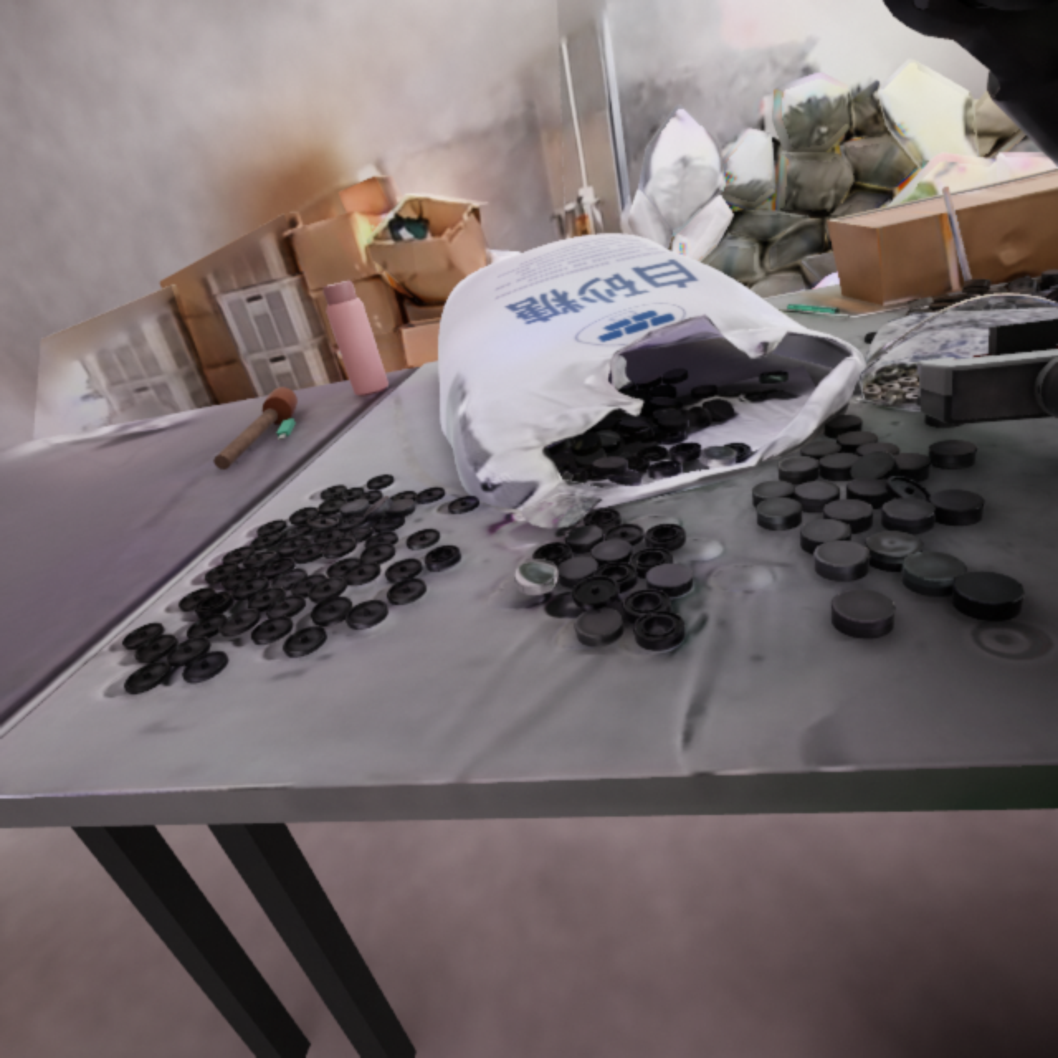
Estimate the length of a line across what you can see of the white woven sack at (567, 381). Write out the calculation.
Real span: about 49.0 cm
Edges: (441, 420), (786, 316)
Apparent span = sqrt((786 - 441)^2 + (420 - 316)^2) = 360 px
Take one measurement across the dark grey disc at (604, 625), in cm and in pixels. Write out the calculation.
Real span: about 3.3 cm
Edges: (575, 632), (622, 622)
Apparent span = sqrt((622 - 575)^2 + (632 - 622)^2) = 48 px
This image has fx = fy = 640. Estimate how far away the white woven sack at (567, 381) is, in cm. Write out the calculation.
Depth = focal length * real span / apparent span = 640 * 49.0 / 360 = 87.1 cm
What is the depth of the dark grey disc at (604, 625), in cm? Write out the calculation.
Depth = focal length * real span / apparent span = 640 * 3.3 / 48 = 44.0 cm
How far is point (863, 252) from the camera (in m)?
1.024
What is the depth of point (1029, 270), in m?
0.978
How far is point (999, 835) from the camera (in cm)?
94.1
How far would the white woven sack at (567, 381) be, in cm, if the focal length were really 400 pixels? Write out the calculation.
Depth = focal length * real span / apparent span = 400 * 49.0 / 360 = 54.4 cm
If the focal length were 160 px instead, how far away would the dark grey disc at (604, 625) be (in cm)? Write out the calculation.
Depth = focal length * real span / apparent span = 160 * 3.3 / 48 = 11.0 cm
